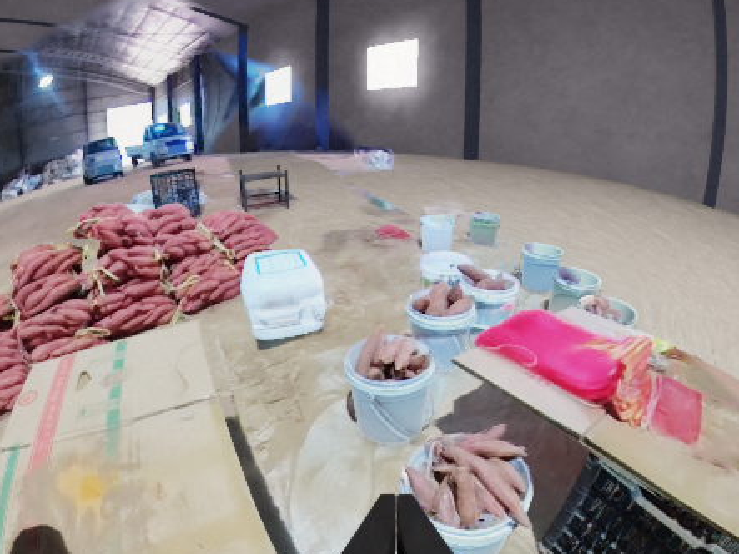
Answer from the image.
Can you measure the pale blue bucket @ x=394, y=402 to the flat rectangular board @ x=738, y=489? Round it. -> Best guess: 68 cm.
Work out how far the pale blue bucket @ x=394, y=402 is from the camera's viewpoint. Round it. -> Estimated at 77 cm.
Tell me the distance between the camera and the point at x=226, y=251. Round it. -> The point at x=226, y=251 sits about 168 cm away.
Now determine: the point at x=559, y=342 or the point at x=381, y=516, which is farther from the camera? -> Farther: the point at x=559, y=342
